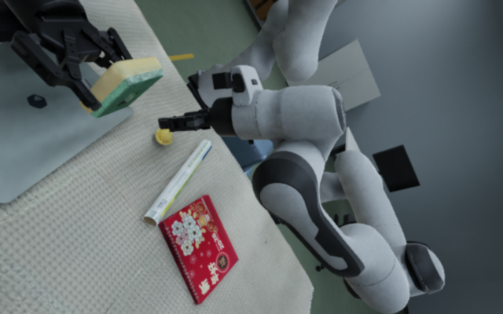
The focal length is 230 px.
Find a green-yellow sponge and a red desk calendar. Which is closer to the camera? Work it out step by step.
Green-yellow sponge: pixel (141, 76), depth ≈ 29.8 cm
Red desk calendar: pixel (200, 228), depth ≈ 60.2 cm
Depths: 29.8 < 60.2
Closer to the camera: green-yellow sponge
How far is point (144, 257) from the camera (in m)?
0.485
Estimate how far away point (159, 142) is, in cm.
59.7
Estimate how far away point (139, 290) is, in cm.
45.8
